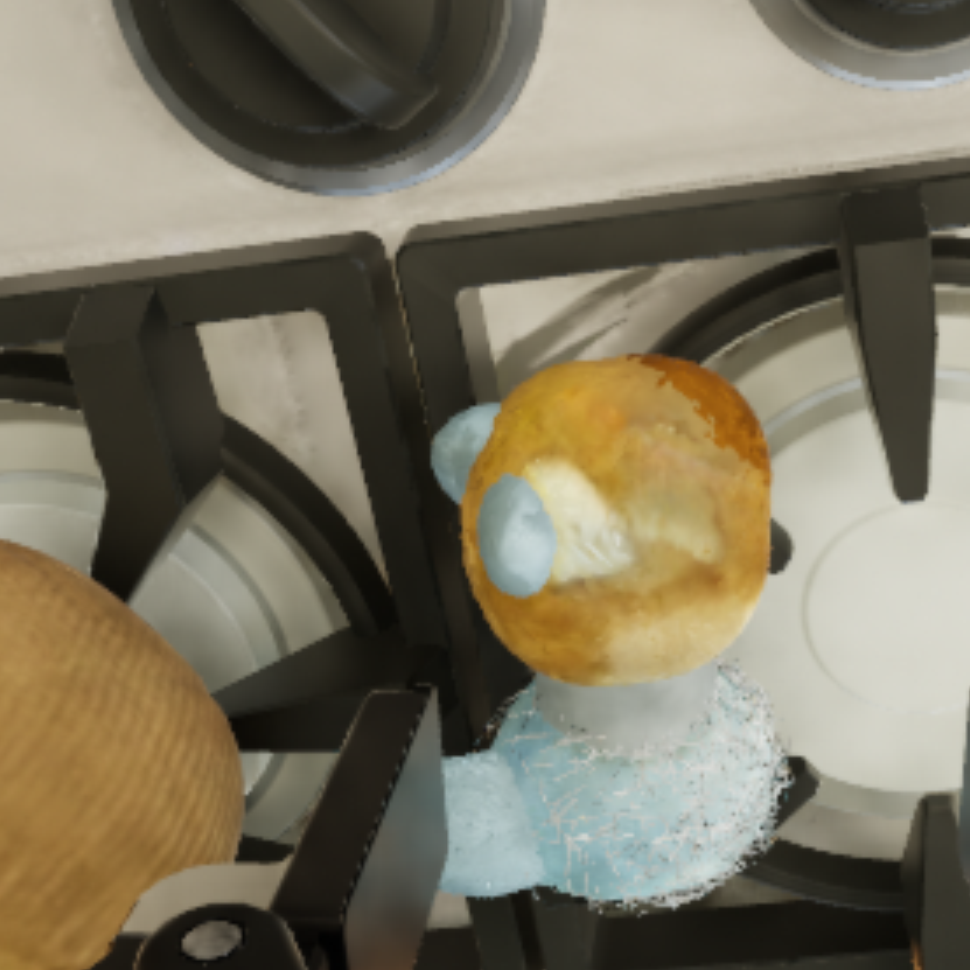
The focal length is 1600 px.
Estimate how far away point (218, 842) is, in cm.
21.7
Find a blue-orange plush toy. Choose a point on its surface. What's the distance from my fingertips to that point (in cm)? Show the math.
Where the fingertips would meet: pixel (714, 740), depth: about 17.4 cm
Blue-orange plush toy: pixel (590, 793), depth: about 20.8 cm
Ahead = object depth - fingertip depth = 20.8 - 17.4 = 3.4 cm
Right of the fingertips: about -1.6 cm
Down from the fingertips: about 1.2 cm
Distance = sqrt(ahead^2 + right^2 + down^2) = sqrt(3.4^2 + (-1.6)^2 + 1.2^2) = 3.9 cm
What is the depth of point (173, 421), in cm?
22.9
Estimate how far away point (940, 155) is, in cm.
22.6
